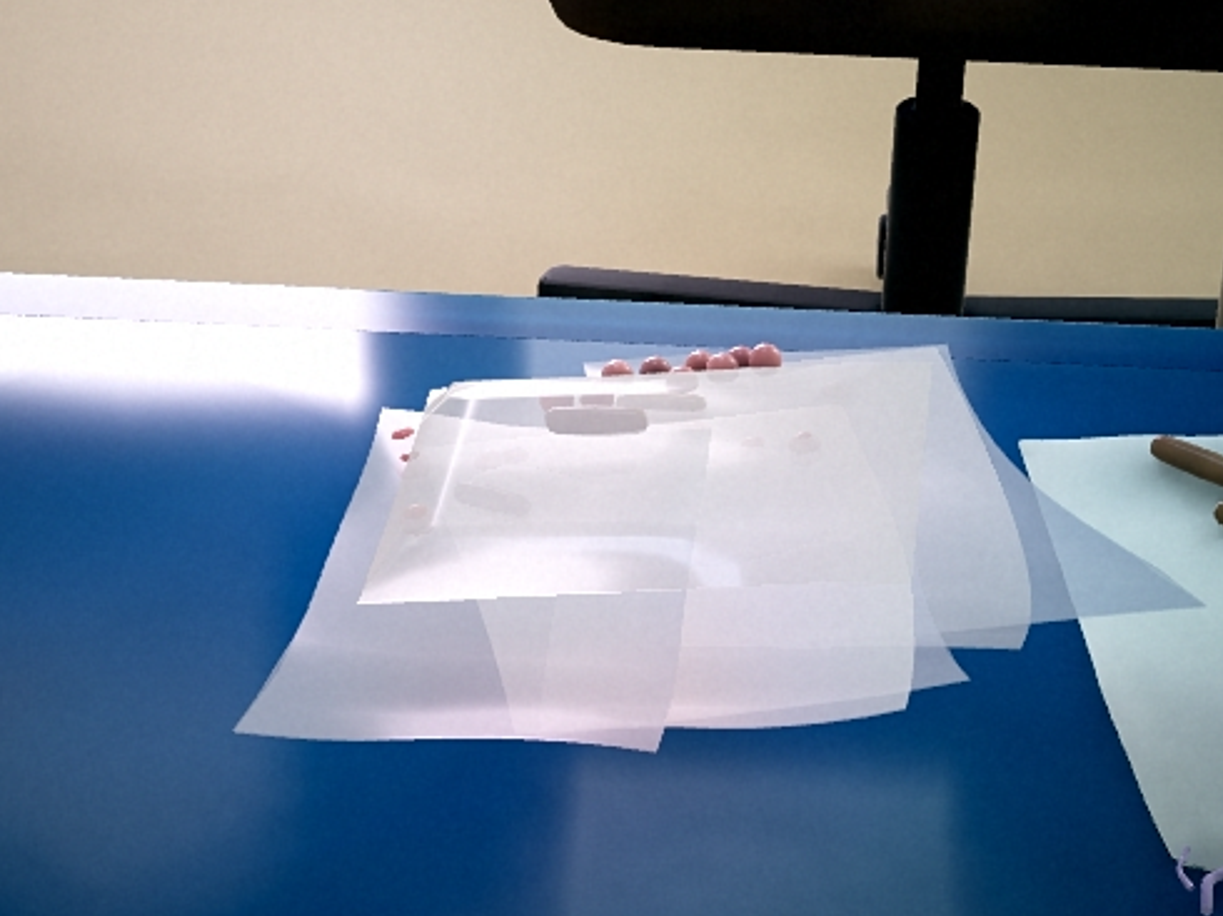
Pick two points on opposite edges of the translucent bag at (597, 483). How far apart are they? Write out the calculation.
Actual span ≈ 9.0 cm
Edges: (396, 490), (923, 472)
Span in pixels = sqrt((923 - 396)^2 + (490 - 472)^2) = 527 px
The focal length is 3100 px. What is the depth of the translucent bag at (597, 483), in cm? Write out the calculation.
Distance = focal length * actual span / span in pixels = 3100 * 9.0 / 527 = 52.9 cm
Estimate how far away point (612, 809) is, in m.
0.48
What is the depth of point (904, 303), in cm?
200.6
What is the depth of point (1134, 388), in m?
0.60
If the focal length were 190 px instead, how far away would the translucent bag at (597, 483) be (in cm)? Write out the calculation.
Distance = focal length * actual span / span in pixels = 190 * 9.0 / 527 = 3.2 cm
